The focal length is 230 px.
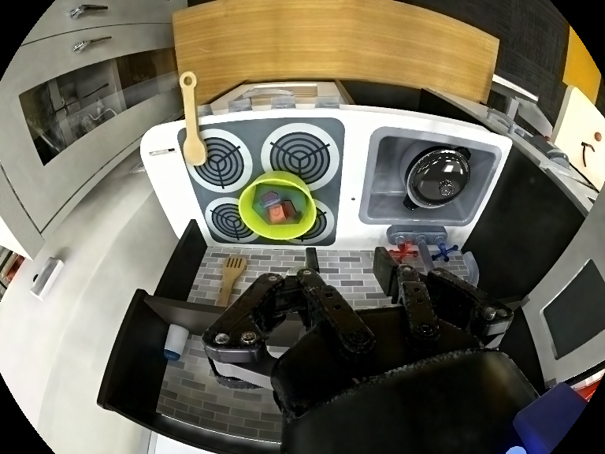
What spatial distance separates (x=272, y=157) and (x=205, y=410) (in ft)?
1.314

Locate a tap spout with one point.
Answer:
[473,266]

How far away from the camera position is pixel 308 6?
1.588ft

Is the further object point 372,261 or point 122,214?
point 122,214

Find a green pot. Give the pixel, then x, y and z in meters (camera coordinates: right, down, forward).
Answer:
(256, 221), at (-0.078, -0.010, 0.387)

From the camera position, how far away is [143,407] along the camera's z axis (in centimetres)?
20.7

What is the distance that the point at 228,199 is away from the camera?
0.395m

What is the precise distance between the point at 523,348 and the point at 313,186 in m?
0.457

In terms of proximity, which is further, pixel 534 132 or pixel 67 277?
pixel 534 132

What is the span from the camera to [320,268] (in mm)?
442

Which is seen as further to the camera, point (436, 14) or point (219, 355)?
point (436, 14)

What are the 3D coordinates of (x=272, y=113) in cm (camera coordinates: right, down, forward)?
(-4.1, -15.5, 28.7)

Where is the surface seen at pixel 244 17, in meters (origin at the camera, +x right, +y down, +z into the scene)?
(-0.185, -0.670, 0.509)

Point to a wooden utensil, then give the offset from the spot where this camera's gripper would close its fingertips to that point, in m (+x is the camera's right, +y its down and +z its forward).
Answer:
(196,155), offset (-0.197, -0.134, 0.152)

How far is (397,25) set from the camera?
49.7 centimetres

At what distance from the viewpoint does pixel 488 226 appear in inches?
13.97

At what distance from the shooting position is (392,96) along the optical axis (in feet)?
2.076

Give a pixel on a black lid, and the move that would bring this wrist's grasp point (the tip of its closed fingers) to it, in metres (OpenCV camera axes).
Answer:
[443,180], offset (0.198, -0.098, 0.155)

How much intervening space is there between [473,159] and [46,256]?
3.757ft

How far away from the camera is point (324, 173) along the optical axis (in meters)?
0.351

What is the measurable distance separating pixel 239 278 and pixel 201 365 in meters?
0.181
